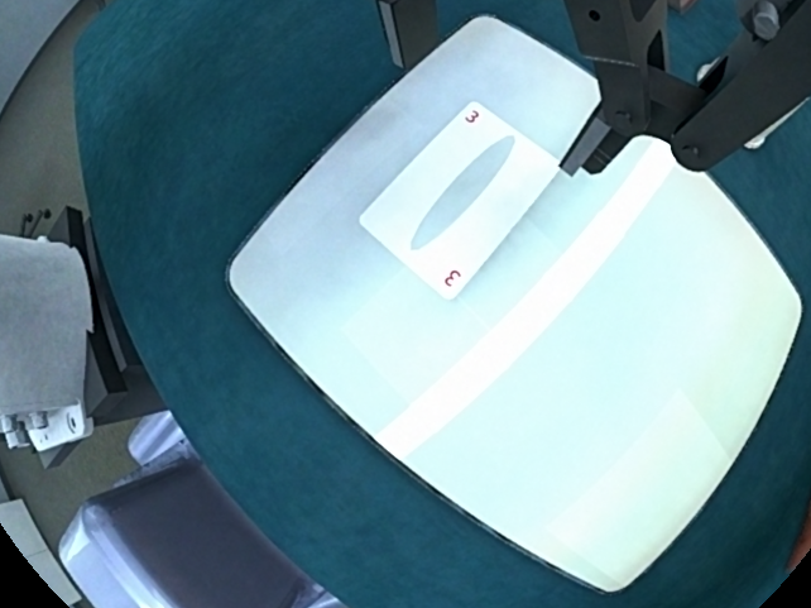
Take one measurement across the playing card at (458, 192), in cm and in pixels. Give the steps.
Real span ≈ 5.7 cm
Opposite edges: (416, 156), (506, 233)
Span in pixels = √((506 - 416)² + (233 - 156)²) = 118 px
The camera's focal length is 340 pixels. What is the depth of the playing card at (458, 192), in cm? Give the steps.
Distance from the camera = focal length × real span / span in pixels = 340 × 5.7 / 118 = 16.4 cm
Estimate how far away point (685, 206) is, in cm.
14.3
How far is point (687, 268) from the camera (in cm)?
13.7
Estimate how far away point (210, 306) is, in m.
0.165
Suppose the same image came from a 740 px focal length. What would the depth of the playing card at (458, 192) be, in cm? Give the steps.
Distance from the camera = focal length × real span / span in pixels = 740 × 5.7 / 118 = 35.7 cm
